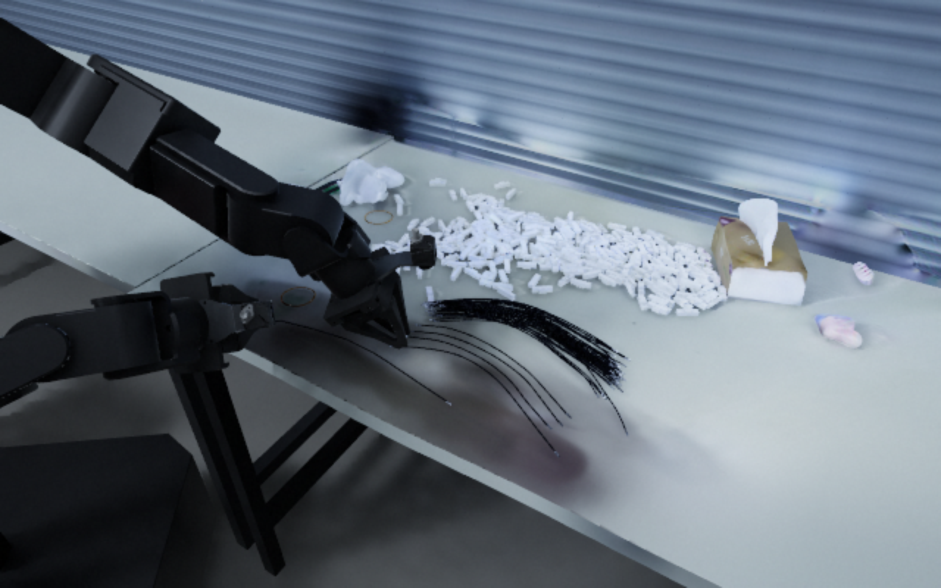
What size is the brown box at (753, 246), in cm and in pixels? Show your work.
True size ≈ 15.1 cm
Edges: (740, 204), (772, 302)
Apparent size = √((772 − 740)² + (302 − 204)²) = 103 px
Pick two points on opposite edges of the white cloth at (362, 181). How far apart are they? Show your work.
True size ≈ 11.8 cm
Edges: (336, 183), (404, 179)
Apparent size = √((404 − 336)² + (183 − 179)²) = 68 px
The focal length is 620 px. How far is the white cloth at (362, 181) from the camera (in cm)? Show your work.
Distance = focal length × true size / apparent size = 620 × 11.8 / 68 = 107.6 cm
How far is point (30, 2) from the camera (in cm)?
181.3
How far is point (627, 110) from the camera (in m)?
1.06
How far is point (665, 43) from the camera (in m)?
0.97
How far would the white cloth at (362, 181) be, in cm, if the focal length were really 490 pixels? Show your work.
Distance = focal length × true size / apparent size = 490 × 11.8 / 68 = 85.0 cm
